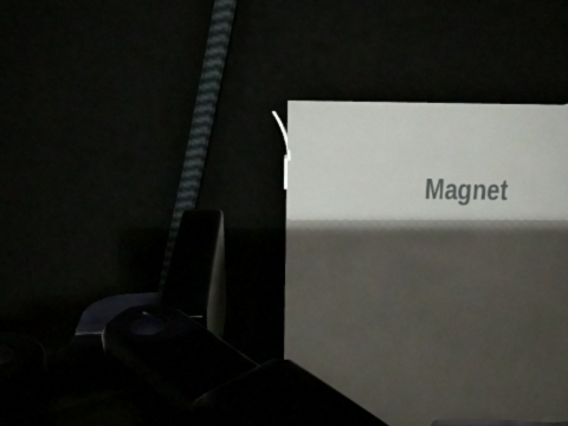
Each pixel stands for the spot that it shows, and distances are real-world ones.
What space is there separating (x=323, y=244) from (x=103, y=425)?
0.09 meters

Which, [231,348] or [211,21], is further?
[211,21]

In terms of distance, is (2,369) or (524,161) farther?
(524,161)

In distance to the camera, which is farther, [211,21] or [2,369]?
[211,21]

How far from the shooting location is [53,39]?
0.636ft

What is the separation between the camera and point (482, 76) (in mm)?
197

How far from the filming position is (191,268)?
13.5 centimetres

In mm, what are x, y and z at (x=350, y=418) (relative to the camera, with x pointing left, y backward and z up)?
(-7, -91, -22)

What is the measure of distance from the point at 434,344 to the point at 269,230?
0.05m

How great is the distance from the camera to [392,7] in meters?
0.19

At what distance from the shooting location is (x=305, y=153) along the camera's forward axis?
0.19 m

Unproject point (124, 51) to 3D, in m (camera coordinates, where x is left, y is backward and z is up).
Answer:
(0.036, -0.195, 0.036)

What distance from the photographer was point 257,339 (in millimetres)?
228

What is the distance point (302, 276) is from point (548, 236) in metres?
0.06

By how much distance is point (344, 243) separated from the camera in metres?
0.20

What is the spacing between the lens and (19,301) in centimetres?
22.2
